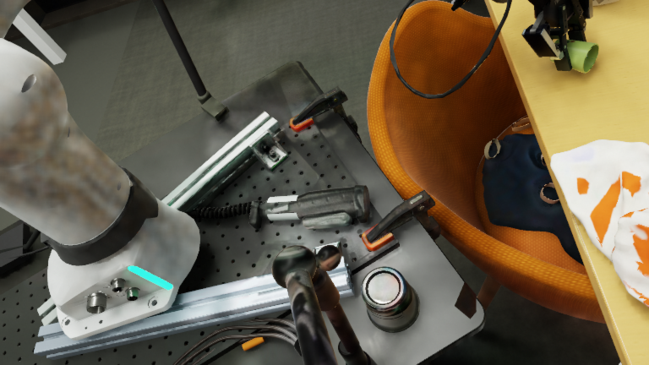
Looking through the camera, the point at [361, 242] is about 648 mm away.
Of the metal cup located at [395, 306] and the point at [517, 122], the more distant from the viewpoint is the point at [517, 122].
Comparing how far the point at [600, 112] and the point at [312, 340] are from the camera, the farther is the point at [600, 112].
